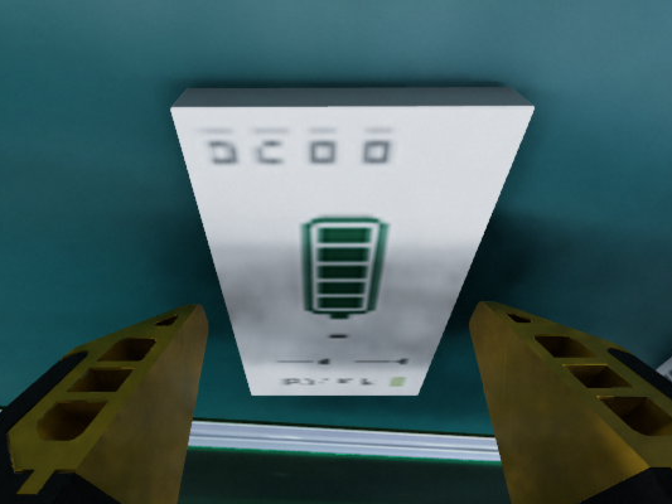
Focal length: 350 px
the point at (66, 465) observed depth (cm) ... 5.9
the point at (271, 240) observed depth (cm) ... 9.7
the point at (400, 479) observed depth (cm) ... 34.4
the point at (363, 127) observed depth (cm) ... 7.7
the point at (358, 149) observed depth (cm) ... 8.0
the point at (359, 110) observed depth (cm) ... 7.4
